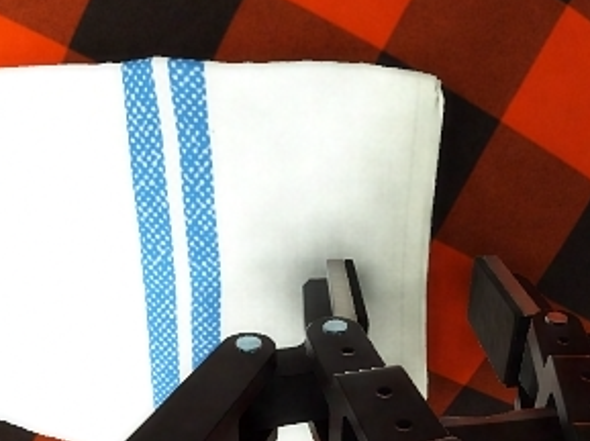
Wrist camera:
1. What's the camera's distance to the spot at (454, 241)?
16.9 centimeters.
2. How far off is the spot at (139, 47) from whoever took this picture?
15.2 centimeters.
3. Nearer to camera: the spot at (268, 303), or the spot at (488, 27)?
The spot at (488, 27).
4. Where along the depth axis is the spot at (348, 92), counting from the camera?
15.0 centimeters.
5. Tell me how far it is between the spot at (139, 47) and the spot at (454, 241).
10.8 centimeters.
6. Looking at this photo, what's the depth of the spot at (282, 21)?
14.9 centimeters.
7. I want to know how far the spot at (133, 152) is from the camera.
15.6 centimeters.
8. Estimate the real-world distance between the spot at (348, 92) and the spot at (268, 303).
6.6 centimeters.
